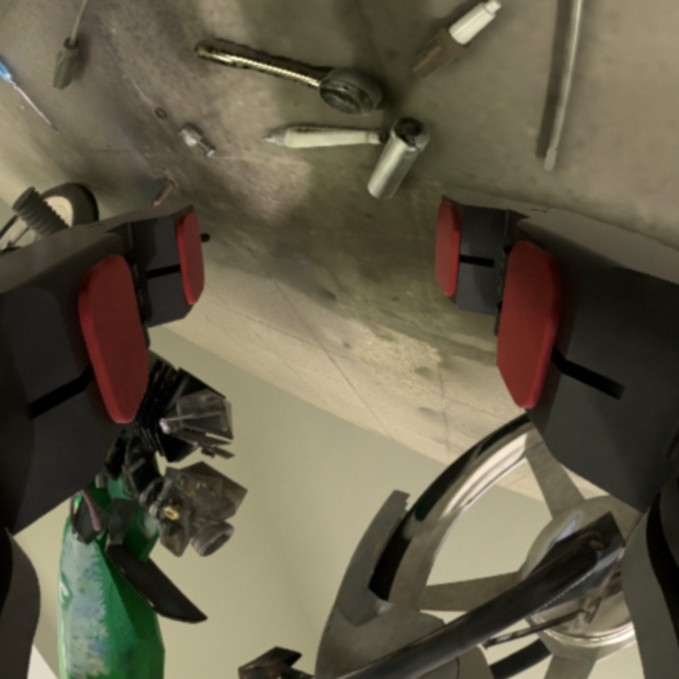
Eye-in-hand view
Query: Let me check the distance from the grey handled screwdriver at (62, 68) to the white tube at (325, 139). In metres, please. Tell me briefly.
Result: Roughly 0.340 m in a straight line.
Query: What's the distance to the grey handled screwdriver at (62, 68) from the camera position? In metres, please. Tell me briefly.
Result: The camera is 0.290 m from the grey handled screwdriver at (62, 68).
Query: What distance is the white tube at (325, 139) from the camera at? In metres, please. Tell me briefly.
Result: Around 0.280 m.
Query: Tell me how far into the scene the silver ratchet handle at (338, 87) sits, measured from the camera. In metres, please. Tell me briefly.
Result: The silver ratchet handle at (338, 87) sits about 0.218 m away.
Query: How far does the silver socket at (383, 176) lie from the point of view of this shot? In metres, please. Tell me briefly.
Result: Estimated at 0.277 m.
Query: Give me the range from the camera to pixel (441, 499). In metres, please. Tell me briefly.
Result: It's 0.429 m away.
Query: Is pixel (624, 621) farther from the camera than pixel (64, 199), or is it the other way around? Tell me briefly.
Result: Pixel (64, 199) lies farther out.
